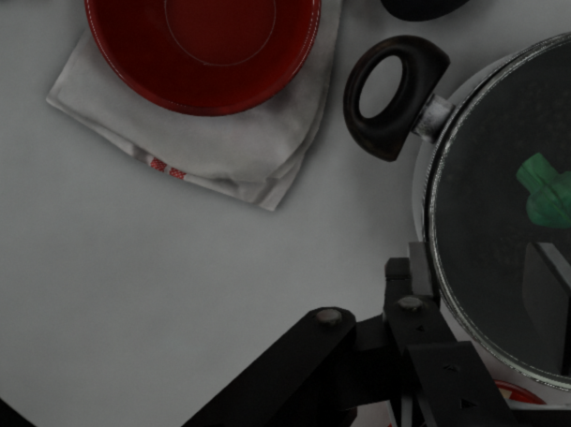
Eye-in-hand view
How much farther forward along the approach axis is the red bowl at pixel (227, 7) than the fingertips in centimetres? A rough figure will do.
29 centimeters
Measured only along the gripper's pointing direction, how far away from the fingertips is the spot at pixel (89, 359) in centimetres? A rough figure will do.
26 centimeters
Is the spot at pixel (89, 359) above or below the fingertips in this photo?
Below
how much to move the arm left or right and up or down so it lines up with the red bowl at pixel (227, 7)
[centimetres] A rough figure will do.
Left: 15 centimeters, then up: 9 centimeters
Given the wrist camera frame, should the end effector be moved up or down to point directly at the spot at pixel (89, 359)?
Down
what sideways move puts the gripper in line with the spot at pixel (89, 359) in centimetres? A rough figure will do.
Left: 28 centimeters
